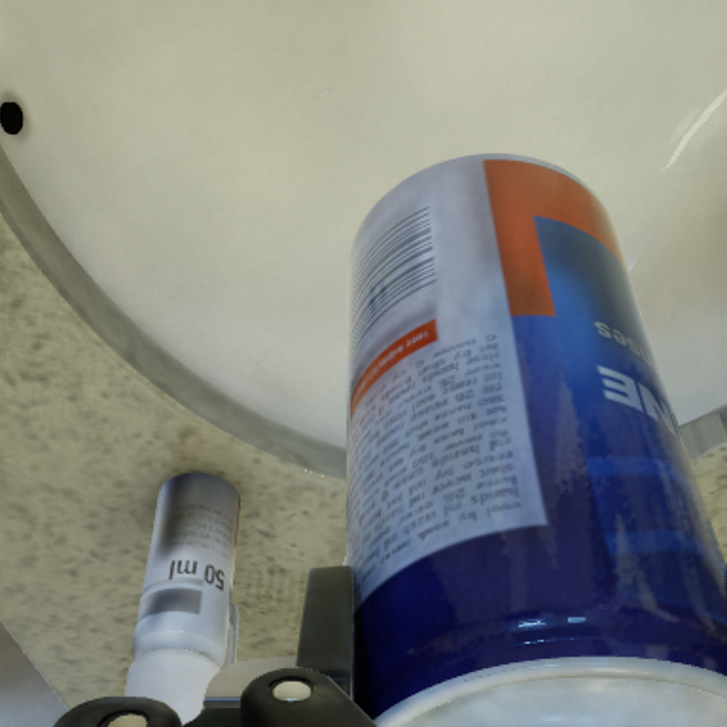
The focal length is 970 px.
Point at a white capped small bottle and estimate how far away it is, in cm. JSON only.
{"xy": [197, 621], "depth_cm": 36.6}
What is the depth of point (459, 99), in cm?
44.3
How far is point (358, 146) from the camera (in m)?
0.44
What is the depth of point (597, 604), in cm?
12.7
